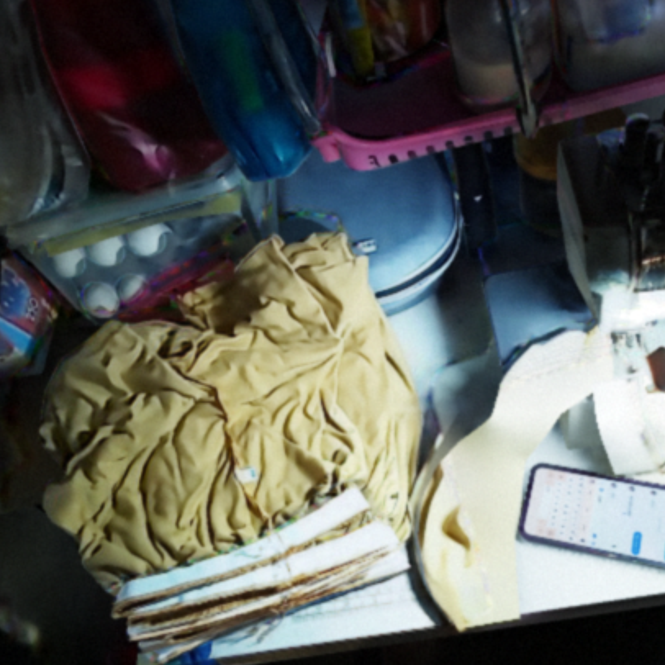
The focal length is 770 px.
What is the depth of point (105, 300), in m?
0.915
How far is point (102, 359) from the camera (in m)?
0.827
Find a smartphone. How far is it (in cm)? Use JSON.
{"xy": [592, 516], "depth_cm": 70.8}
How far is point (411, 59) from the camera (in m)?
0.745
